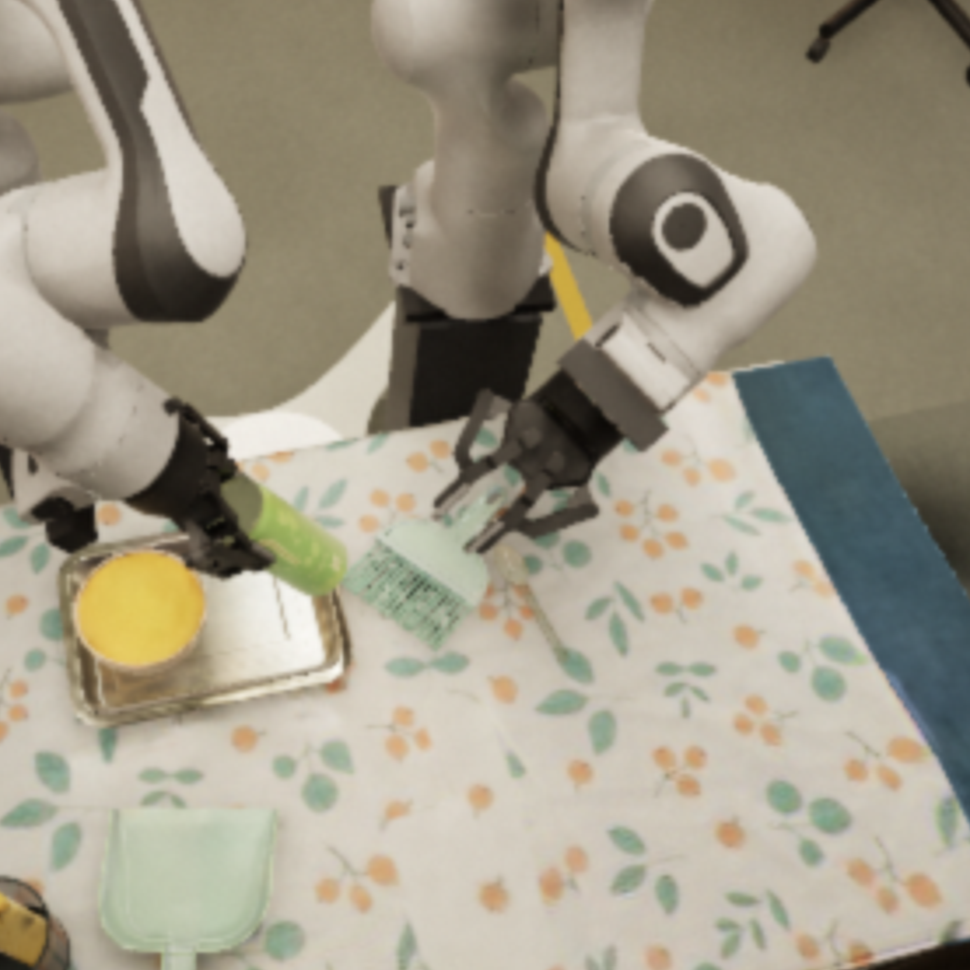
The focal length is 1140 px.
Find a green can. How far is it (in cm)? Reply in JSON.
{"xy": [299, 558], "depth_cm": 93.6}
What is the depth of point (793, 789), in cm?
99.6
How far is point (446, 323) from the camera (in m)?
1.272
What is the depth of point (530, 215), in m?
1.190
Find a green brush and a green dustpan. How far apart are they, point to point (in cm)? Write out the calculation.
Green brush: at (432, 562), depth ≈ 110.0 cm
Green dustpan: at (187, 912), depth ≈ 92.5 cm
Offset across the image ≈ 34.7 cm
Depth offset = 110.0 − 92.5 = 17.5 cm
Straight-line distance = √(offset across the image² + depth offset²) = √(34.7² + 17.5²) = 38.9 cm
